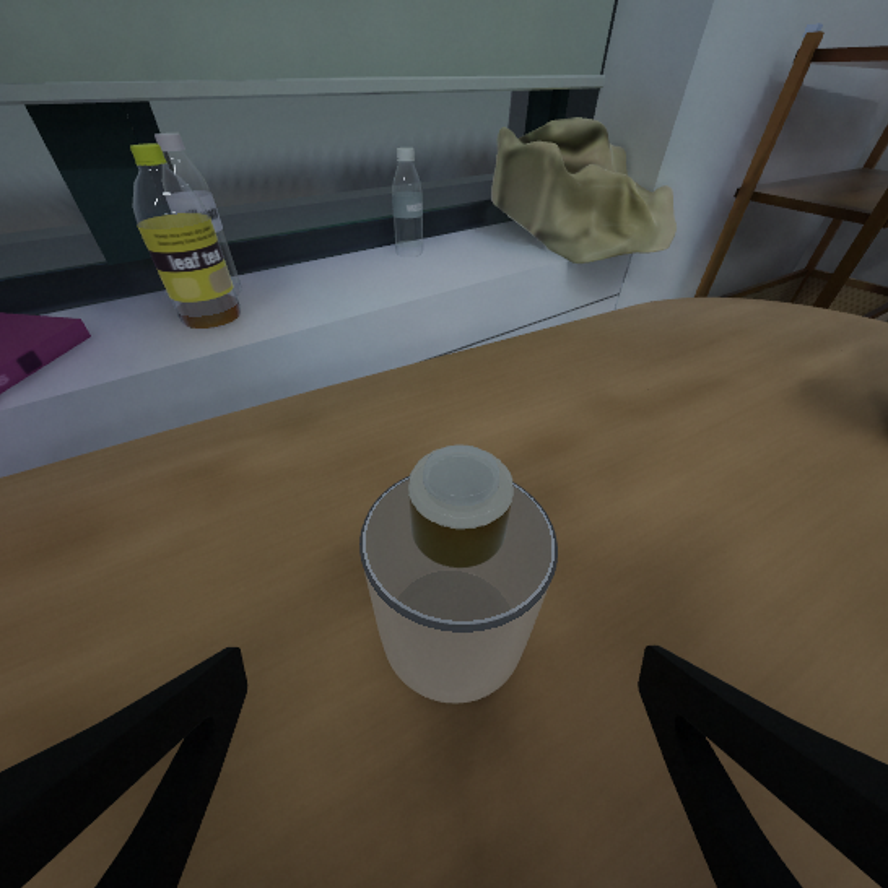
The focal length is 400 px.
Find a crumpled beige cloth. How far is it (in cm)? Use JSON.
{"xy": [568, 179], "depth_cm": 72.9}
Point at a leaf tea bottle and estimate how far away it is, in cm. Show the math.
Position in the image: (186, 248)
Edge pixels: (148, 249), (211, 220)
Span in the image = √((211 − 148)² + (249 − 220)²) = 69 px
Actual span ≈ 8.5 cm
Depth = focal length × actual span ÷ span in the image = 400 × 8.5 ÷ 69 = 49.3 cm
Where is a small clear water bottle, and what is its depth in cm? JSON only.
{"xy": [409, 241], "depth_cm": 77.5}
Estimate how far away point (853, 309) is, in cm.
127.4
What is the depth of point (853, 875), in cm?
12.9
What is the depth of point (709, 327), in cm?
42.3
